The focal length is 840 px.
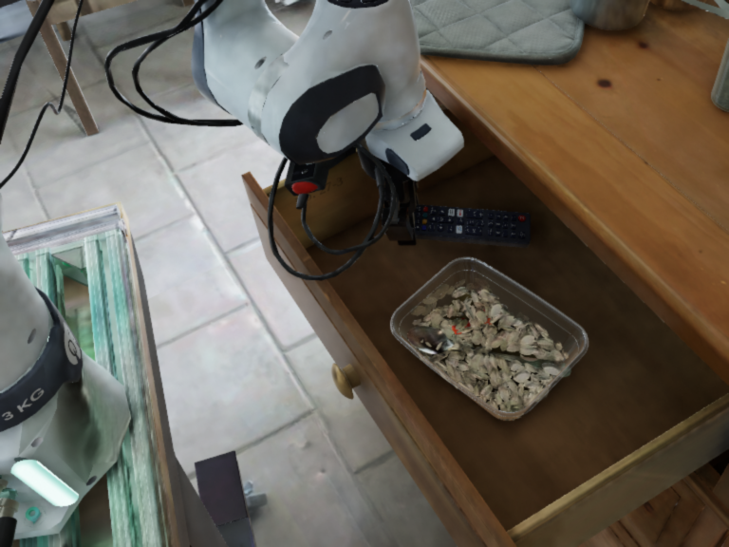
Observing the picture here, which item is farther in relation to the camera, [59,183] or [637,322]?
[59,183]

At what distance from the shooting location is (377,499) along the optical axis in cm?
151.7

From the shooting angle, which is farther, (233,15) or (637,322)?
(637,322)

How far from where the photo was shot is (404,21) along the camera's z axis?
29.02 inches

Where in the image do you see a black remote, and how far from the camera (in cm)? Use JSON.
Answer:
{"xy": [512, 225], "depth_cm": 99.5}

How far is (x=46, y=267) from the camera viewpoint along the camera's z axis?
0.846 meters

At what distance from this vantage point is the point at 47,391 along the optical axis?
0.608 m

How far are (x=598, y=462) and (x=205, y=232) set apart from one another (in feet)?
4.198

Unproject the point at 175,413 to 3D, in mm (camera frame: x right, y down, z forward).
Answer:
(-373, 275, 1661)

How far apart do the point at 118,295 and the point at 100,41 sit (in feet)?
6.116

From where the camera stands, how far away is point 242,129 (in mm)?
2171

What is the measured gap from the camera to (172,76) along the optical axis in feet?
7.649

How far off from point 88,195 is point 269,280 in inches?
21.68

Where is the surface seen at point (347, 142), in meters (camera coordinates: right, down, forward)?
(-0.015, -0.117, 0.757)

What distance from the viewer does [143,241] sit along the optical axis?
195.4 centimetres

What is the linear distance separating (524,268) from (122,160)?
1.391 m

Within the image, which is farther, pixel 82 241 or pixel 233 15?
pixel 82 241

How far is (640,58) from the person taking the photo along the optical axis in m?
0.875
